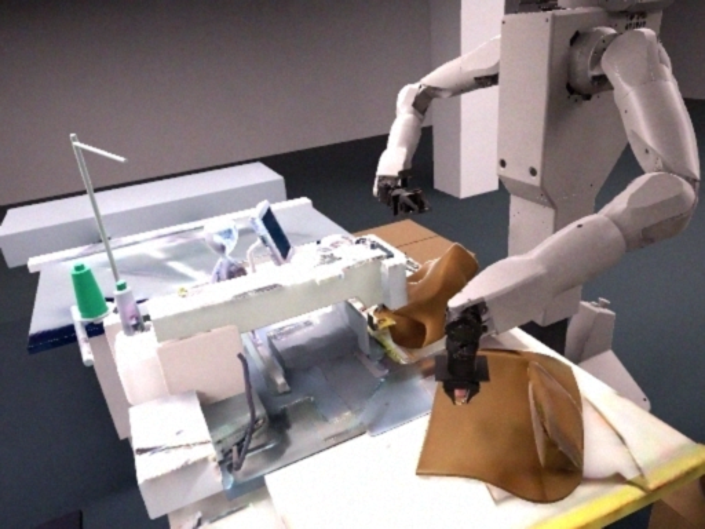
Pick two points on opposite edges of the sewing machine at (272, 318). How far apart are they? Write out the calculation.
True span ≈ 68.9 cm
Endpoints: (118, 370), (406, 274)
Apparent span = √((406 - 118)² + (370 - 274)²) = 304 px
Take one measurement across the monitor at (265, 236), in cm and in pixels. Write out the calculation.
True span ≈ 18.4 cm
Endpoints: (257, 206), (272, 261)
Apparent span = √((272 - 257)² + (261 - 206)²) = 57 px
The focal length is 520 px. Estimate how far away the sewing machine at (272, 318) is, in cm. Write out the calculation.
Distance from the camera = focal length × true span / apparent span = 520 × 68.9 / 304 = 117.9 cm
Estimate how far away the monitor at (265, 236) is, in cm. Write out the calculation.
Distance from the camera = focal length × true span / apparent span = 520 × 18.4 / 57 = 167.9 cm
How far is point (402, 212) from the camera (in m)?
1.57
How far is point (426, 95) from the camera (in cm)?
185.8
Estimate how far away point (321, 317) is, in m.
1.43
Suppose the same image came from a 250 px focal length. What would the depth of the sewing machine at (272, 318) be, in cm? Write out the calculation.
Distance from the camera = focal length × true span / apparent span = 250 × 68.9 / 304 = 56.7 cm
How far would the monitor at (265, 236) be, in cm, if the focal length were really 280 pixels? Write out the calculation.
Distance from the camera = focal length × true span / apparent span = 280 × 18.4 / 57 = 90.4 cm
